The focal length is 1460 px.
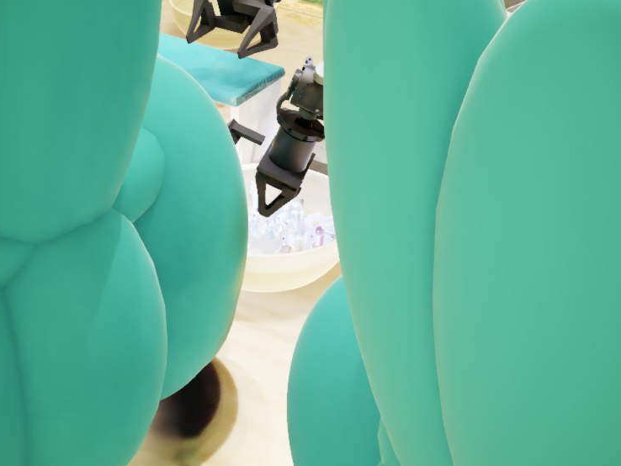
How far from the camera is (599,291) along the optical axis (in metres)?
0.820

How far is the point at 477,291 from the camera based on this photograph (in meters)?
0.891

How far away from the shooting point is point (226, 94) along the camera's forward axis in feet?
7.410

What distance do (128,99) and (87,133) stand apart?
56 millimetres

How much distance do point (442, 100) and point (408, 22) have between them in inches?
2.10

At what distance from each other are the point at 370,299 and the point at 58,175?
496 mm

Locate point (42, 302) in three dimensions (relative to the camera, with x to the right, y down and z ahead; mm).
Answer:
(-274, 71, 1490)

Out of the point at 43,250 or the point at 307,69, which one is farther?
the point at 307,69

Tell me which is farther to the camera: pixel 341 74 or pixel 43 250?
pixel 43 250

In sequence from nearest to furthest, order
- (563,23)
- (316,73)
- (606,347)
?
1. (563,23)
2. (606,347)
3. (316,73)

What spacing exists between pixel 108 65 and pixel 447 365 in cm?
55.3

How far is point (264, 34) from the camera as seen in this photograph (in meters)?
2.201

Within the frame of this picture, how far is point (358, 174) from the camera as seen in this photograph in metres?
0.985

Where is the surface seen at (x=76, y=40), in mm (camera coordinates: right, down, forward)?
(-214, -176, 1334)

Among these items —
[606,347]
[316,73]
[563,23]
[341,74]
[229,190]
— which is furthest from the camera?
[316,73]

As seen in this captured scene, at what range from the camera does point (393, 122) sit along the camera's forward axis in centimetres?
93.8

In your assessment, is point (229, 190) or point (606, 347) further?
point (229, 190)

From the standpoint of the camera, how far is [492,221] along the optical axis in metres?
0.853

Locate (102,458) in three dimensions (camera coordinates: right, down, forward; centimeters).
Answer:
(-22.9, 24.7, 160.0)

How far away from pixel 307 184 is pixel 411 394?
1.247 metres

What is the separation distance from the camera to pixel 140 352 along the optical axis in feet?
5.150

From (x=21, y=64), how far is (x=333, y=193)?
40.9cm

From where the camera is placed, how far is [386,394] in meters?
1.096
